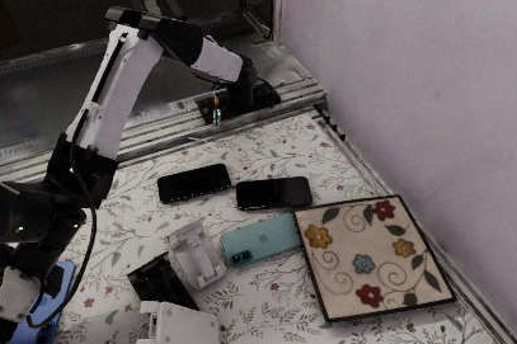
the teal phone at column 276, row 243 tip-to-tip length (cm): 13.7
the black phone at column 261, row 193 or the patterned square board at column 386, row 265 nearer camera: patterned square board
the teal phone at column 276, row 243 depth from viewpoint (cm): 66.3
